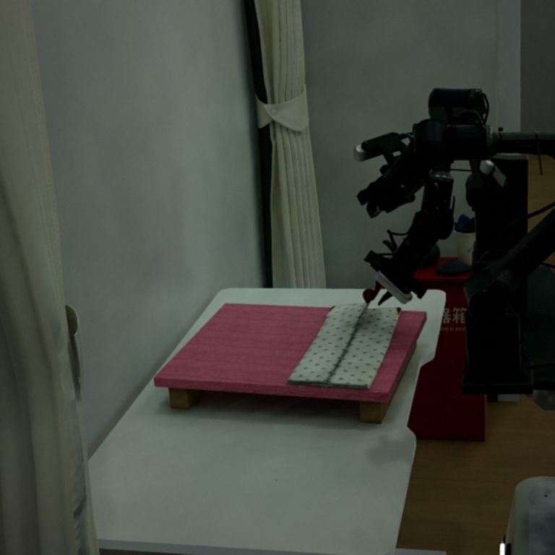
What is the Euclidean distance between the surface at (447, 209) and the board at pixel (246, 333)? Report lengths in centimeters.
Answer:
In the real scene, the surface at (447, 209) and the board at pixel (246, 333) are separated by 52 centimetres, point to point.
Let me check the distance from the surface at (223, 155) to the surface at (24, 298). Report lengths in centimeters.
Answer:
Measured point to point, the surface at (223, 155) and the surface at (24, 298) are 161 centimetres apart.
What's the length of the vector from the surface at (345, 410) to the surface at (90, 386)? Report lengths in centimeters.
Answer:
The estimated distance from the surface at (90, 386) to the surface at (345, 410) is 50 centimetres.
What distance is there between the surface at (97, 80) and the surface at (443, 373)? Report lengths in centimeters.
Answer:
Straight-line distance, the surface at (97, 80) to the surface at (443, 373): 178 centimetres.
